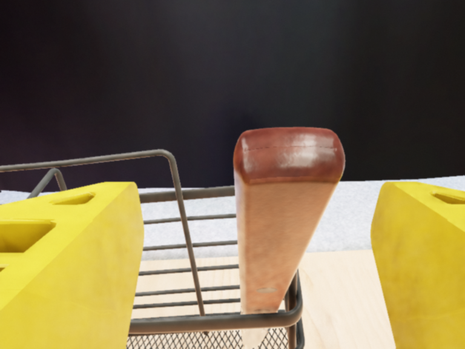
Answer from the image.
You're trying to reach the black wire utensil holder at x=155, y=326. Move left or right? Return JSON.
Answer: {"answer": "left"}
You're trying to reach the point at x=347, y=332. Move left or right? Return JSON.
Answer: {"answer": "right"}
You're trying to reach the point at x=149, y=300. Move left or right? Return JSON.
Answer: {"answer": "left"}
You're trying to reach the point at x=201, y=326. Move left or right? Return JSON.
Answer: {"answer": "left"}
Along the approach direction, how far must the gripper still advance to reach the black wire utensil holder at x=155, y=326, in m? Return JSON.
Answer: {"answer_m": 0.020}
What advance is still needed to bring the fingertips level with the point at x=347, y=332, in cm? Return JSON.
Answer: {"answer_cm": 10.4}
